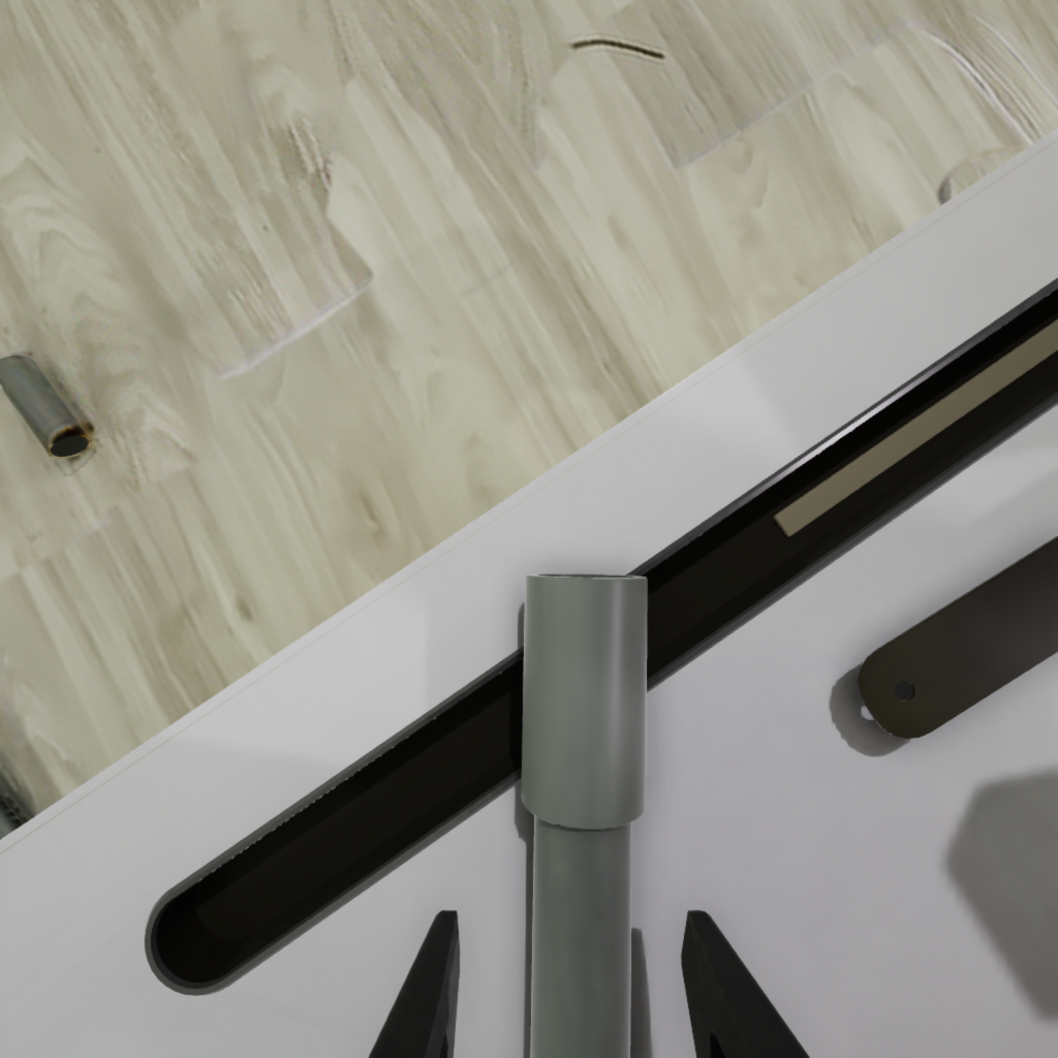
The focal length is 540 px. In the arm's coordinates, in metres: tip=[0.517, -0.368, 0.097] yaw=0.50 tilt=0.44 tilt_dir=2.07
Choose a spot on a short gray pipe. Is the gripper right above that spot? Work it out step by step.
Short gray pipe: pixel (609, 711)
Where the gripper would land: (567, 898)
Gap right in the image ≈ 0.008 m
Gap up in the image ≈ 0.036 m
Image right, in the arm's axes = (cos(yaw), sin(yaw)) = (cos(0.50), sin(0.50)) = (0.878, 0.479)
Image up, in the arm's axes = (-sin(yaw), cos(yaw)) = (-0.479, 0.878)
Move = gap right × image right + gap up × image up = 0.008 × (0.878, 0.479) + 0.036 × (-0.479, 0.878) = (-0.010, 0.035) m
Goal = tip + move = (0.517, -0.368) + (-0.010, 0.035) = (0.507, -0.333) m
Length of the move = √((-0.010)² + 0.035²) = 0.036 m
Lined up (within 0.02 m)? 0.036 ≥ 0.02, so no
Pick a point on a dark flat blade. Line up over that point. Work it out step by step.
Dark flat blade: pixel (1006, 640)
Where the gripper would land: (567, 898)
Gap right in the image ≈ 0.099 m
Gap up in the image ≈ 0.048 m
Image right, in the arm's axes = (cos(yaw), sin(yaw)) = (cos(0.50), sin(0.50)) = (0.878, 0.479)
Image up, in the arm's axes = (-sin(yaw), cos(yaw)) = (-0.479, 0.878)
Move = gap right × image right + gap up × image up = 0.099 × (0.878, 0.479) + 0.048 × (-0.479, 0.878) = (0.064, 0.090) m
Goal = tip + move = (0.517, -0.368) + (0.064, 0.090) = (0.581, -0.278) m
Length of the move = √(0.064² + 0.090²) = 0.110 m
Lined up before the move (within 0.02 m)? 0.110 ≥ 0.02, so no
